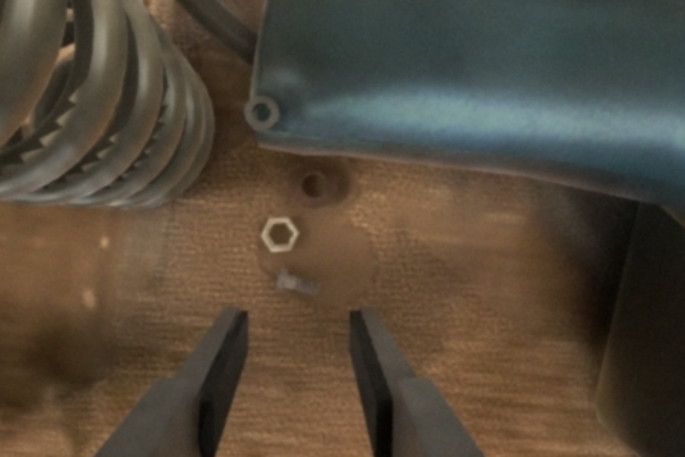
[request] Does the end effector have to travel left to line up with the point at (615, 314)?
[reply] No
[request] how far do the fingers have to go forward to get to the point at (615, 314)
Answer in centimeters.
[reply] 2.9 centimeters
